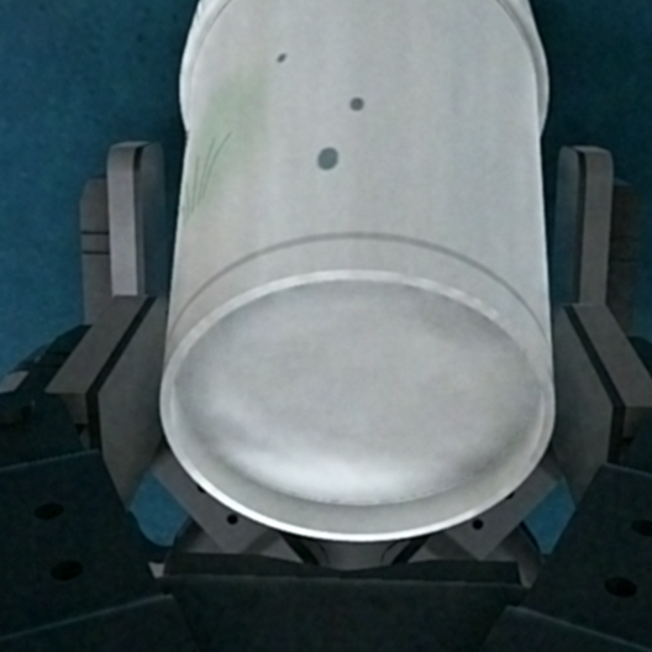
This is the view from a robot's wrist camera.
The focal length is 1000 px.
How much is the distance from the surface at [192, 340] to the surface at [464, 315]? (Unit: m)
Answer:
roughly 0.035 m
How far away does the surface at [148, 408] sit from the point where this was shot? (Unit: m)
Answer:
roughly 0.147 m
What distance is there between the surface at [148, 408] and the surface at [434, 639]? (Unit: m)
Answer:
roughly 0.076 m
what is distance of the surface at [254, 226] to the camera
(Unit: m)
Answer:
roughly 0.128 m
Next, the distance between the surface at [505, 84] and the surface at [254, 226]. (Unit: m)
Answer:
roughly 0.057 m
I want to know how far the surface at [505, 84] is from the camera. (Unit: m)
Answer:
roughly 0.161 m
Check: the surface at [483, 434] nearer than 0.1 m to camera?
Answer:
no
